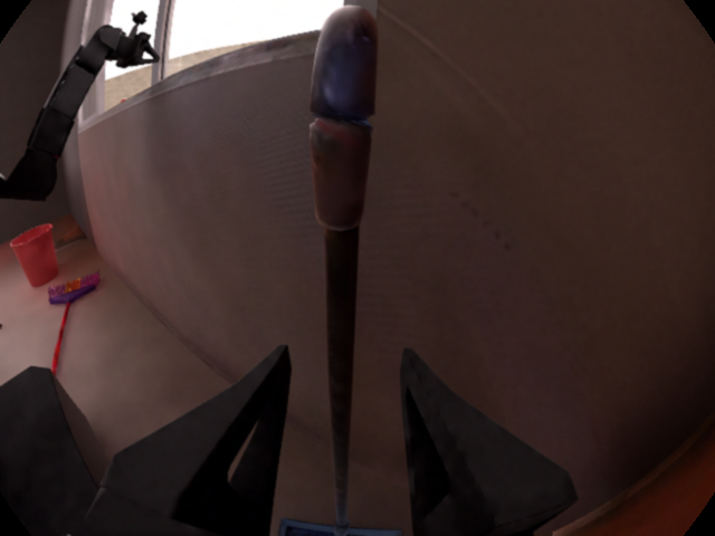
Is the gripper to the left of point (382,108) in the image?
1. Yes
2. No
1
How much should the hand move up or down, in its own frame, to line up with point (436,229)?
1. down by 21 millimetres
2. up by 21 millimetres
1
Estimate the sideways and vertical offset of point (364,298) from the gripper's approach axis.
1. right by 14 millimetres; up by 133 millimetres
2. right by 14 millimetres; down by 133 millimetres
2
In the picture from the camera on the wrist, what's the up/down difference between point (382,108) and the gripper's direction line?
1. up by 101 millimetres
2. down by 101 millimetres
1
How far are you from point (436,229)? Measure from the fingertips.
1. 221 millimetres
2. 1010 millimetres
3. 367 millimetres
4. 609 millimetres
1
